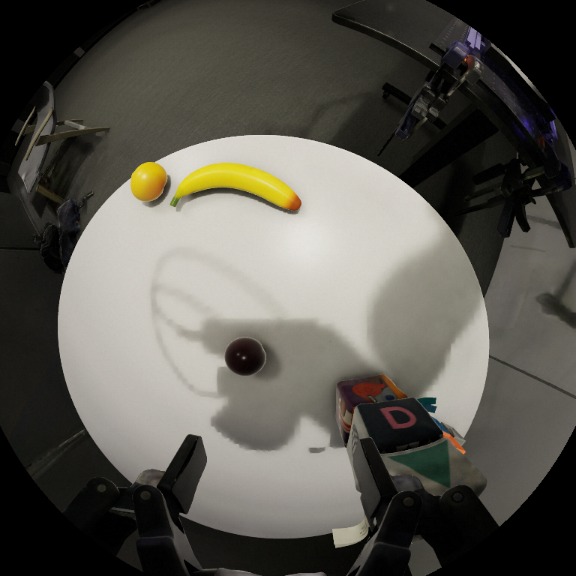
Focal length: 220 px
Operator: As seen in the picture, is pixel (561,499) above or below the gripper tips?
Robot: below
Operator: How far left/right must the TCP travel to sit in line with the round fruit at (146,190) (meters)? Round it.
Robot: left by 0.20 m
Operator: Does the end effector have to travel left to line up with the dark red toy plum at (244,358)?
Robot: yes
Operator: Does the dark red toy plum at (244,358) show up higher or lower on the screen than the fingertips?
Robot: higher
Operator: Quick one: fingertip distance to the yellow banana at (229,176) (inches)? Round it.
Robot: 11 in
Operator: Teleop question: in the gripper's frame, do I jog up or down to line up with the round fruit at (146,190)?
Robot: up
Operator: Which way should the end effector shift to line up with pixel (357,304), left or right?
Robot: right
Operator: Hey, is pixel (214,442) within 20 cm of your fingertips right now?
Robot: no
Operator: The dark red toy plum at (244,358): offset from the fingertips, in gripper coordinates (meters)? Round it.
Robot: left by 0.05 m / down by 0.02 m / forward by 0.15 m
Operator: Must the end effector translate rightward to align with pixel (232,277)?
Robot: no
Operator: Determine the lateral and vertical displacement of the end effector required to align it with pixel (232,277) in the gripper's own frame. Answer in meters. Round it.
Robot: left by 0.07 m / up by 0.08 m
